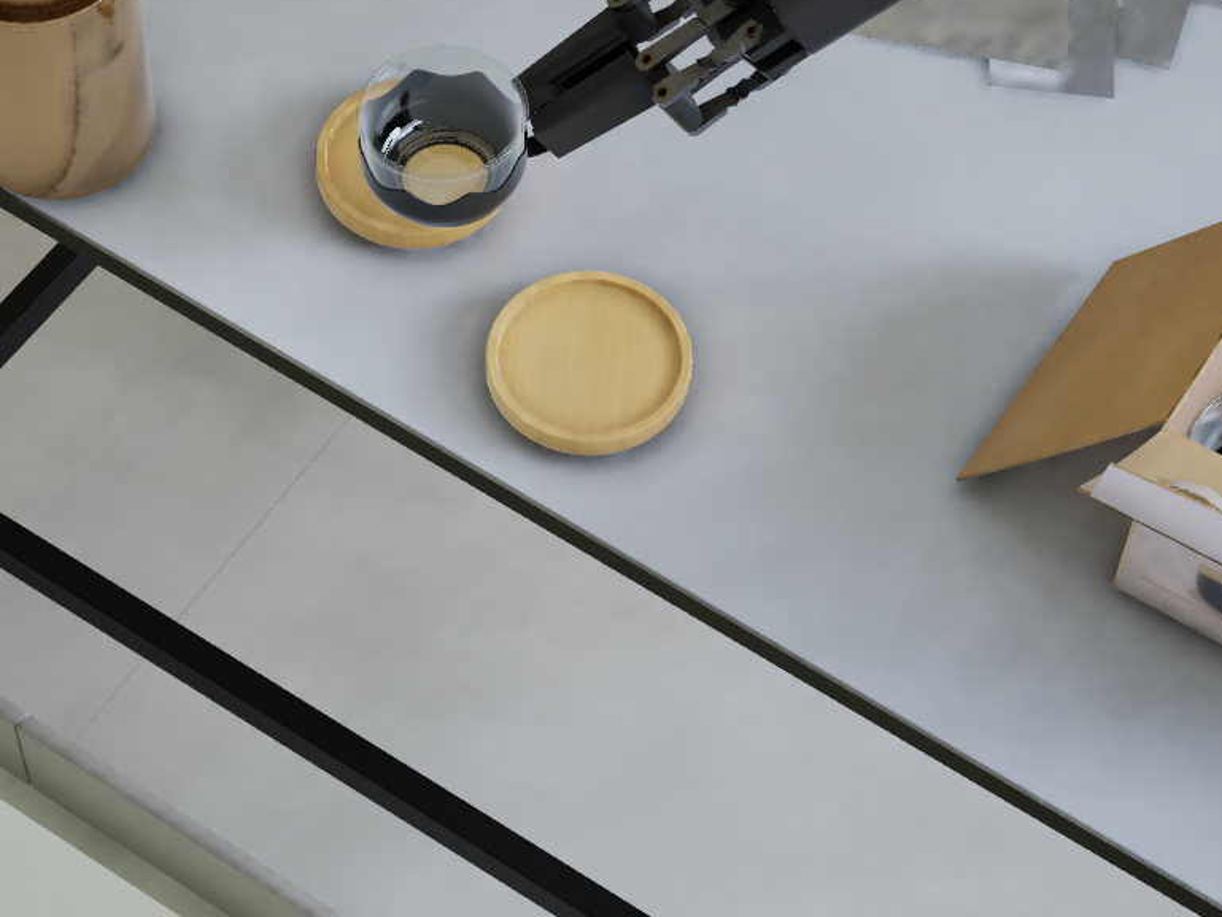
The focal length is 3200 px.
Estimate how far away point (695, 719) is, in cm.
216.5
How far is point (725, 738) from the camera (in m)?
2.158
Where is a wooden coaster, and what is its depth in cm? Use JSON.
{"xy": [582, 372], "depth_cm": 142.9}
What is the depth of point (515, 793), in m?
2.128
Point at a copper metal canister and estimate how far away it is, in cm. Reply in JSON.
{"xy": [67, 108], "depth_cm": 143.6}
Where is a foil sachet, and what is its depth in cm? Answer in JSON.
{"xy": [1094, 23], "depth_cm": 157.1}
